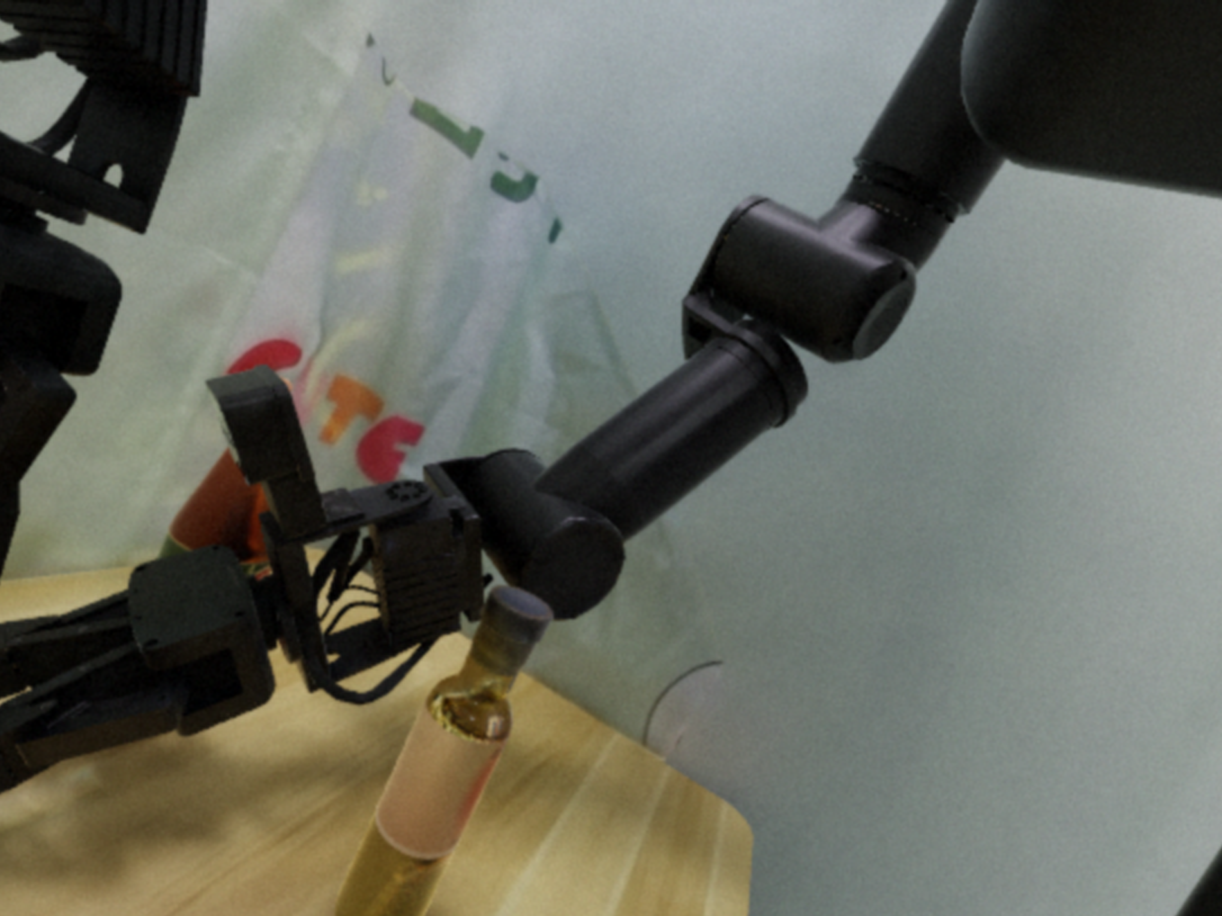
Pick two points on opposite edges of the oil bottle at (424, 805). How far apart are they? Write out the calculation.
True size ≈ 4.4 cm
Edges: (384, 787), (467, 825)
Apparent size = √((467 - 384)² + (825 - 787)²) = 91 px
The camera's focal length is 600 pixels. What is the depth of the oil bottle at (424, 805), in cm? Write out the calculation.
Distance = focal length · true size / apparent size = 600 · 4.4 / 91 = 29.0 cm
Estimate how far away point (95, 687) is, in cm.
26.7
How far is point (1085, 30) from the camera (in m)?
0.145
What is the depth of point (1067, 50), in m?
0.153
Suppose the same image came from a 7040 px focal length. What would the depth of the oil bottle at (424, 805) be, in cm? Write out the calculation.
Distance = focal length · true size / apparent size = 7040 · 4.4 / 91 = 340.4 cm
